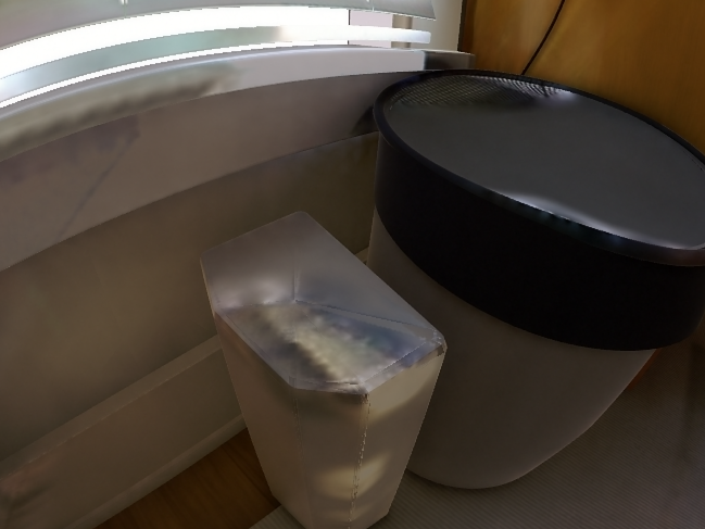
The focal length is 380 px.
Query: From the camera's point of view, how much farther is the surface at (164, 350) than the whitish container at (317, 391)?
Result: Around 7.9 inches.
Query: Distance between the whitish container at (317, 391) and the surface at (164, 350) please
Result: Around 11.1 inches.
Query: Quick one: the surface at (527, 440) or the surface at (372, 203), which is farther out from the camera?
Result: The surface at (372, 203).
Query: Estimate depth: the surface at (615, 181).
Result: Around 11.6 inches.
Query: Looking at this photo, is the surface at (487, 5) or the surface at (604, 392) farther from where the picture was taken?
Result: The surface at (487, 5).
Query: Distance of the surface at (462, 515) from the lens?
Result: Around 16.3 inches.
